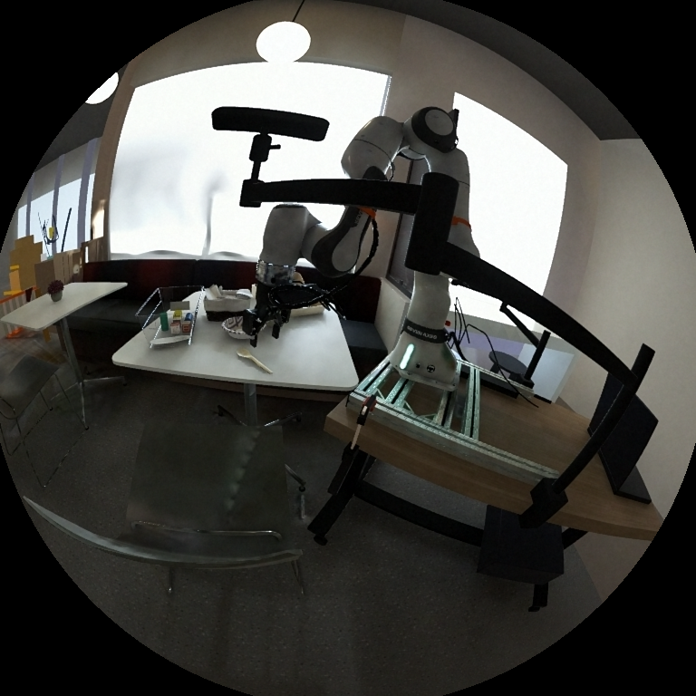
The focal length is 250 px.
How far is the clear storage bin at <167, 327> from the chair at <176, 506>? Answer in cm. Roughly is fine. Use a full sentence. Measured point to point, the clear storage bin at <167, 327> and the chair at <176, 506> are 51 centimeters apart.
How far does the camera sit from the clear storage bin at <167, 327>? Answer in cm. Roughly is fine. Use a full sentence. Relative to the camera, the clear storage bin at <167, 327> sits at a depth of 58 centimeters.
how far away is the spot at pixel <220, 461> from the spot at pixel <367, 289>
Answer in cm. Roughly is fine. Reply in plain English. Straight-line distance, the spot at pixel <367, 289> to the spot at pixel <220, 461>: 150 centimeters.
